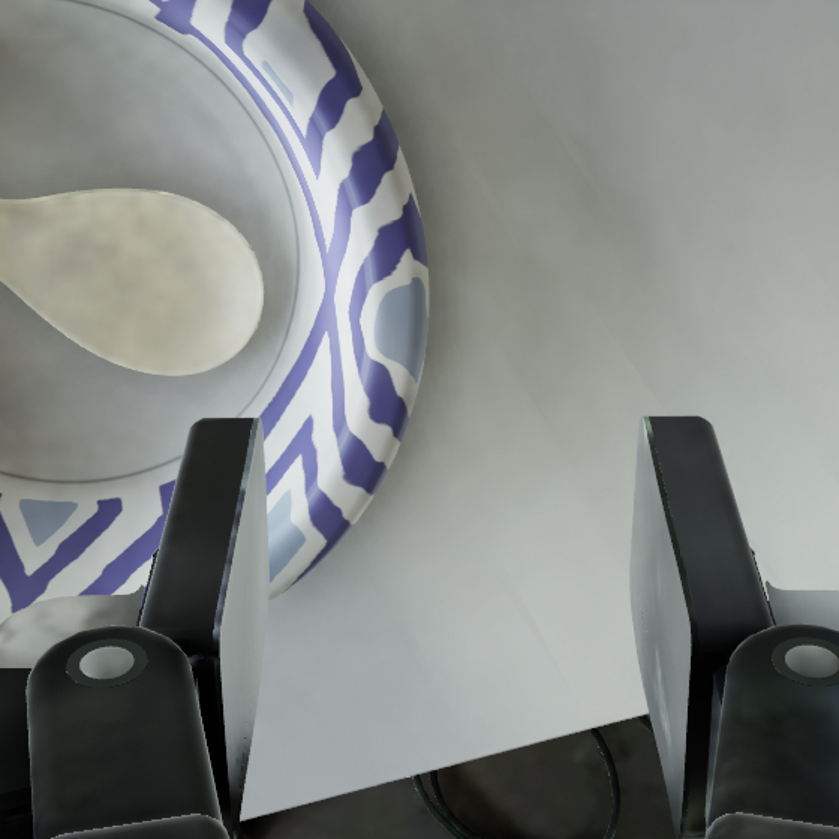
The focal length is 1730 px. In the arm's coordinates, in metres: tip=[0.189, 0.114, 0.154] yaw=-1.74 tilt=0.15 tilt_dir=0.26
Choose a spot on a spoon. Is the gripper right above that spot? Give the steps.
Spoon: pixel (78, 253)
Spot straight below the gripper: (497, 133)
Gap right in the image ≈ -0.079 m
Gap up in the image ≈ -0.022 m
Image right, in the arm's axes = (cos(yaw), sin(yaw)) = (cos(-1.74), sin(-1.74)) = (-0.168, -0.986)
Image up, in the arm's axes = (-sin(yaw), cos(yaw)) = (0.986, -0.168)
Move = gap right × image right + gap up × image up = -0.079 × (-0.168, -0.986) + (-0.022) × (0.986, -0.168) = (-0.008, 0.082) m
New position = tip + move = (0.189, 0.114) + (-0.008, 0.082) = (0.181, 0.196) m
Distance to move = √((-0.008)² + 0.082²) = 0.082 m
Lined up (within 0.02 m)? 0.082 ≥ 0.02, so no
